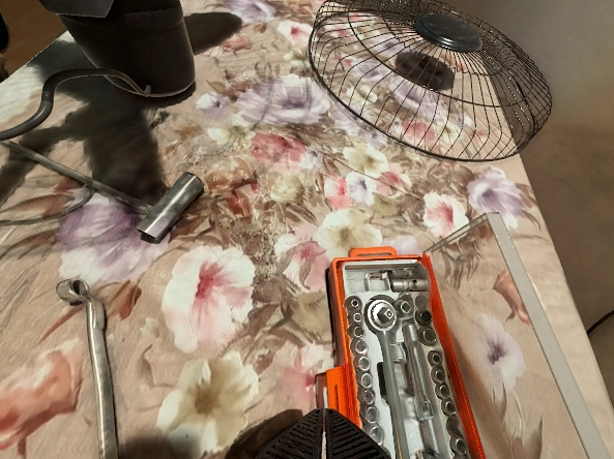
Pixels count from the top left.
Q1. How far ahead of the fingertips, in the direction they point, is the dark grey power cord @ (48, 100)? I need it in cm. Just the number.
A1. 1.4

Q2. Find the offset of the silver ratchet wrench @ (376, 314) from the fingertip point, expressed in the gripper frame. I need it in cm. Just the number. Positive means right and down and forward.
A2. 4.9, -4.4, 6.4

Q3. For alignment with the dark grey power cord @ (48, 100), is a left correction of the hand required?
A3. yes

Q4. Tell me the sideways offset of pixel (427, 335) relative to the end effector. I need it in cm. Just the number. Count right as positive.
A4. 10.2

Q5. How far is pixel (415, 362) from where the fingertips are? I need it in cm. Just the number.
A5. 10.2

